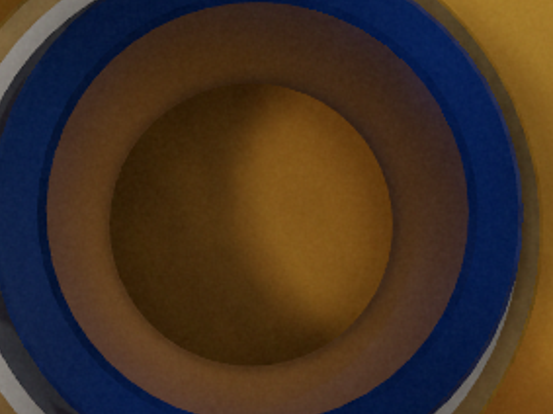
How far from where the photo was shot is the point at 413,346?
0.354 ft

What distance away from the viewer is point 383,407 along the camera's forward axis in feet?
0.34

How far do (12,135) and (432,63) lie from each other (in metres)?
0.06

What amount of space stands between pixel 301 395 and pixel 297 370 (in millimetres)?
23

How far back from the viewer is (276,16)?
11.3cm

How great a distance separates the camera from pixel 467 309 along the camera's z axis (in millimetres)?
105

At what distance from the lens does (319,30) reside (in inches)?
4.54

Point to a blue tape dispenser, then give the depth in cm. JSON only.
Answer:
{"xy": [411, 73], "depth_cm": 10.9}

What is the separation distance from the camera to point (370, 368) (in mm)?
116

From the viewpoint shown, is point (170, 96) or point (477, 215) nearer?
point (477, 215)

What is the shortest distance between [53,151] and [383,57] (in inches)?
1.93

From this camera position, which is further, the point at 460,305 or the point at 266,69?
the point at 266,69

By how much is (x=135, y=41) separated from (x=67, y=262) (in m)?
0.03

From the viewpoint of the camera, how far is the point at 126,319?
136 mm

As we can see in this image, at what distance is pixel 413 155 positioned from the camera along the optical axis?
13.1cm

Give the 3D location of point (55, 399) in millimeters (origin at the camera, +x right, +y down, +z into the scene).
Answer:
(-33, 29, 115)

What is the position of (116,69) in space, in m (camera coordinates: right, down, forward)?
(-0.023, -0.020, 0.110)
